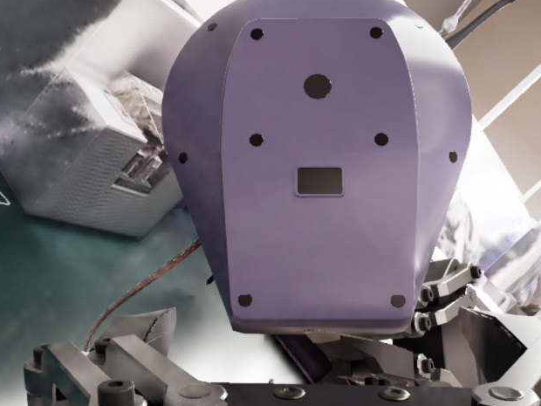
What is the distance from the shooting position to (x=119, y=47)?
1.492 feet

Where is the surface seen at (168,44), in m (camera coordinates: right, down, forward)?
(-0.069, -0.107, 0.482)

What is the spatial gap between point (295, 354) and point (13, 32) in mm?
319

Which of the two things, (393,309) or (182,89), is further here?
(182,89)

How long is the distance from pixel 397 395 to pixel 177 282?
40.9cm

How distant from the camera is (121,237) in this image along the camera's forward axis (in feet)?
1.69

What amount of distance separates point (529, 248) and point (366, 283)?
6.093 ft

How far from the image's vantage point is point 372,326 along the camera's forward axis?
0.777 ft

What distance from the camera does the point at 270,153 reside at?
243 mm

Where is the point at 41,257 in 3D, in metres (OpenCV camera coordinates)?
(-0.133, 0.031, 0.409)

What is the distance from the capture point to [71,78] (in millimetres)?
435

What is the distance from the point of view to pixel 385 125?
0.25m

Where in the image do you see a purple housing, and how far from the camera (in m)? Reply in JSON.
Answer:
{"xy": [344, 124], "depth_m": 0.246}

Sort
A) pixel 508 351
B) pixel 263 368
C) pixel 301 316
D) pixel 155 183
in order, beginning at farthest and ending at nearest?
pixel 263 368
pixel 155 183
pixel 301 316
pixel 508 351

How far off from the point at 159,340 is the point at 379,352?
95 mm

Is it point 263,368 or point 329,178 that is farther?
point 263,368

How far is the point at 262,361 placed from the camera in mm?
543

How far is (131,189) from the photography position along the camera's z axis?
482mm
